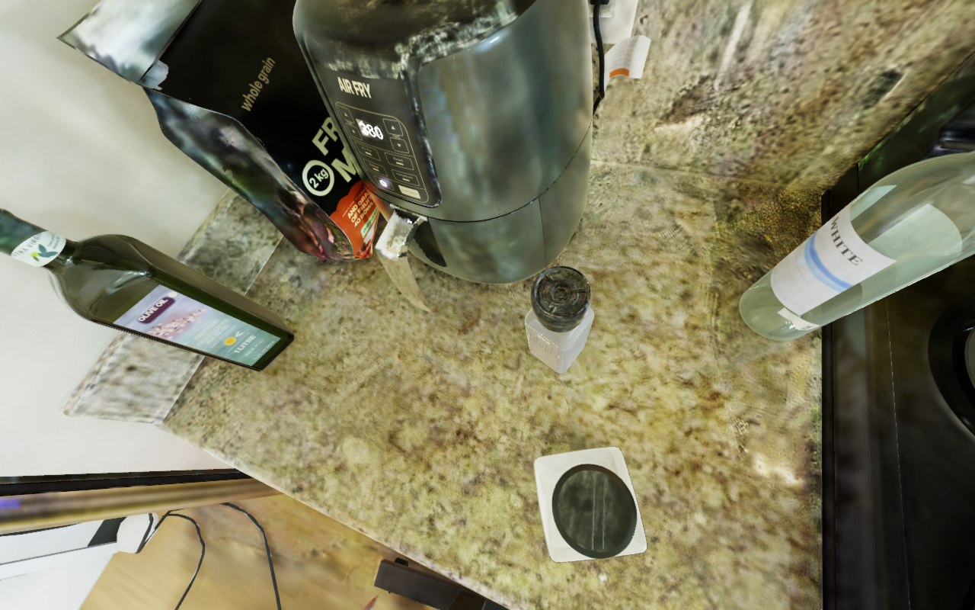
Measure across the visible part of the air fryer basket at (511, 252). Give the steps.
Actual span ≈ 20.4 cm
Edges: (377, 242), (545, 262)
Span in pixels = √((545 - 377)² + (262 - 242)²) = 169 px
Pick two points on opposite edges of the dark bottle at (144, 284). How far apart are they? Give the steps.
Actual span ≈ 9.1 cm
Edges: (130, 333), (155, 248)
Span in pixels = √((155 - 130)² + (333 - 248)²) = 89 px
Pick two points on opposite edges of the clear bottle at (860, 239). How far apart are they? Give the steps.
Actual span ≈ 8.4 cm
Edges: (845, 206), (887, 295)
Span in pixels = √((887 - 845)² + (295 - 206)²) = 98 px
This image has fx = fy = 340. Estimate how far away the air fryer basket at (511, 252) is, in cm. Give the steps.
Depth = focal length × actual span / span in pixels = 340 × 20.4 / 169 = 41.0 cm
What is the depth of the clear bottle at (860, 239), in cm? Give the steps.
Depth = focal length × actual span / span in pixels = 340 × 8.4 / 98 = 29.1 cm
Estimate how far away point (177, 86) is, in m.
0.318
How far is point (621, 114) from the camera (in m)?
0.475
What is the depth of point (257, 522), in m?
1.284
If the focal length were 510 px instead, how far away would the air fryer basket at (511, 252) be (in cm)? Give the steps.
Depth = focal length × actual span / span in pixels = 510 × 20.4 / 169 = 61.6 cm
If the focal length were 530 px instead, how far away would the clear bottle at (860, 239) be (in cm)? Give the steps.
Depth = focal length × actual span / span in pixels = 530 × 8.4 / 98 = 45.4 cm
